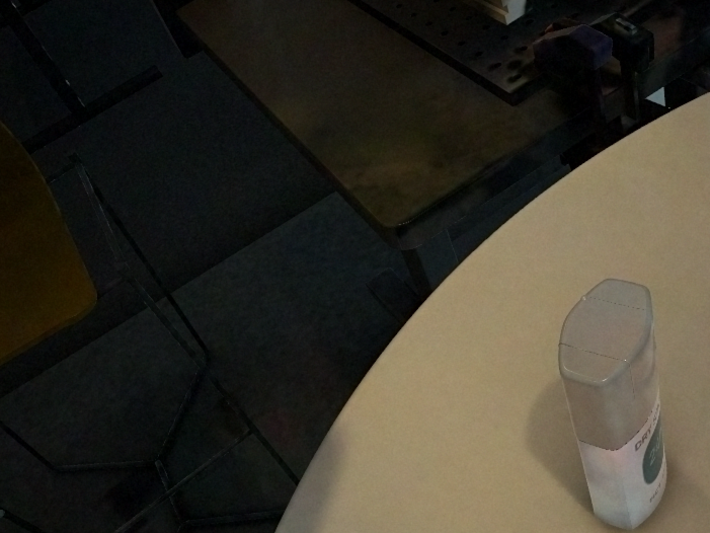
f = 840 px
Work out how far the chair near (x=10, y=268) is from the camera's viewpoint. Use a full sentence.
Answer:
Measured from the camera, the chair near (x=10, y=268) is 131.3cm away.
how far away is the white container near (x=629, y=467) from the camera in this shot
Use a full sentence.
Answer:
The image puts the white container near (x=629, y=467) at a depth of 32.8cm.
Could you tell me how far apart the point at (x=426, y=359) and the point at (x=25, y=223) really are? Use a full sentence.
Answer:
The vector from the point at (x=426, y=359) to the point at (x=25, y=223) has a length of 109.2cm.
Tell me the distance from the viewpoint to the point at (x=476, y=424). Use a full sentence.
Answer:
The point at (x=476, y=424) appears at a camera distance of 42.4cm.
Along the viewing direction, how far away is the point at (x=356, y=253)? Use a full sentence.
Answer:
Along the camera's viewing axis, the point at (x=356, y=253) is 214.2cm out.
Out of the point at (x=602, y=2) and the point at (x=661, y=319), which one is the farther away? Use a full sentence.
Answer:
Of the point at (x=602, y=2) and the point at (x=661, y=319), the one sitting further away is the point at (x=602, y=2).
